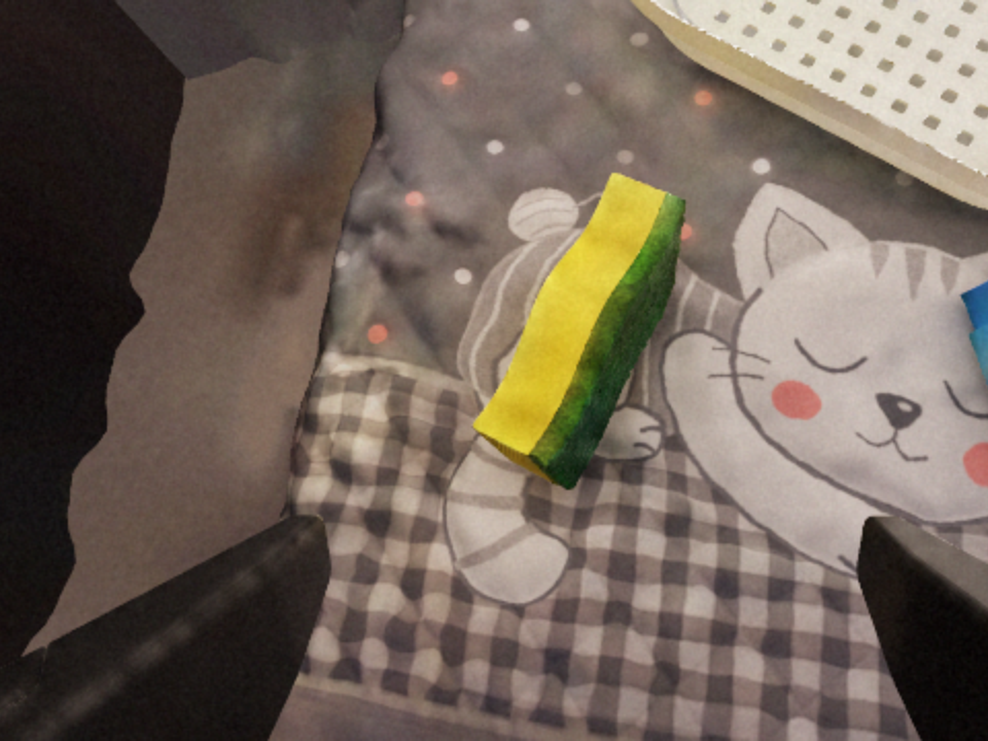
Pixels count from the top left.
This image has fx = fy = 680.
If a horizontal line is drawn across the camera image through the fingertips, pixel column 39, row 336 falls above it.
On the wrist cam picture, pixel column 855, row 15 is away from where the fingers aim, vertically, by 104 millimeters up.
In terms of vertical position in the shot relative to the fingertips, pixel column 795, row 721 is further down.
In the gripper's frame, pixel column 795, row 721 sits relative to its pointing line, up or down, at 150 millimeters down.
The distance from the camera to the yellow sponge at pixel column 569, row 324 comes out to 220 millimeters.
